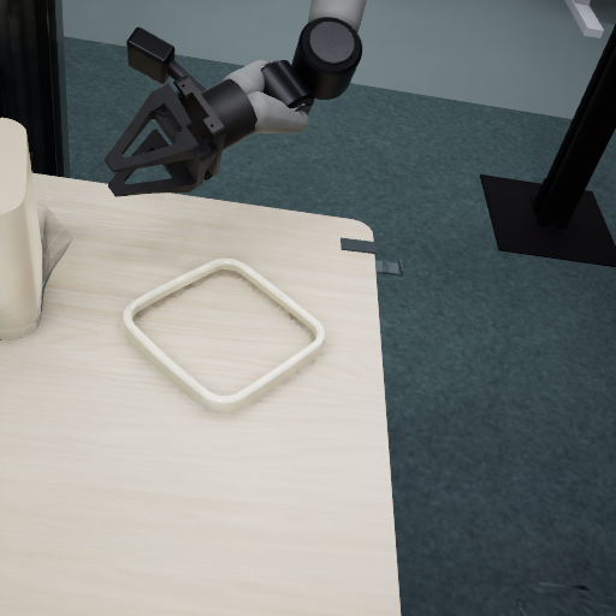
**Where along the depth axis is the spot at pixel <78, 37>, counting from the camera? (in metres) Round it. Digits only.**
2.5

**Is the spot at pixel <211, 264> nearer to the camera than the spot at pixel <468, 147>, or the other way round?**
spot at pixel <211, 264>

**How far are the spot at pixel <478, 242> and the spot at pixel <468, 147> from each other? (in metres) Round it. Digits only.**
0.5

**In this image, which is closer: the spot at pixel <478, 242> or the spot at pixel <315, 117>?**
spot at pixel <478, 242>

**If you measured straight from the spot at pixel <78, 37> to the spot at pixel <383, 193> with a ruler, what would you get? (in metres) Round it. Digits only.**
1.1

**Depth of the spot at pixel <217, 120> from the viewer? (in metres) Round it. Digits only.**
0.7

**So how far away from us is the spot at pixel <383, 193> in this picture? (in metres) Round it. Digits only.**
2.1

